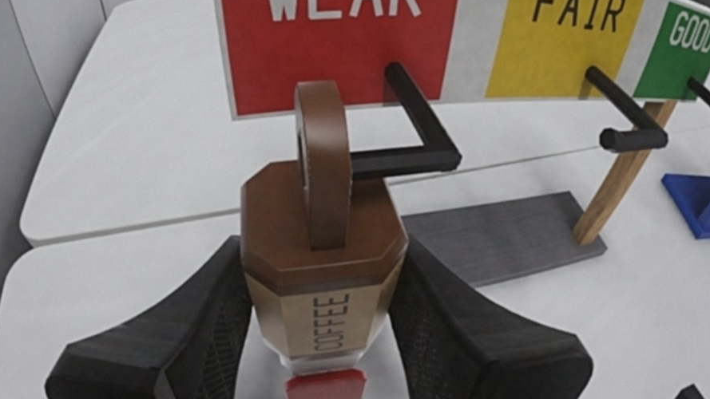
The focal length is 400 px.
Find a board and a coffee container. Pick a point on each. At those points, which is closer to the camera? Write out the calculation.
Board: at (486, 42), depth ≈ 11.5 cm
Coffee container: at (327, 270), depth ≈ 8.6 cm
Depths: 8.6 < 11.5
Closer to the camera: coffee container
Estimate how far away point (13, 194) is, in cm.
31.2
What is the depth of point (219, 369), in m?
0.082
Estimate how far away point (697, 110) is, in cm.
38.9
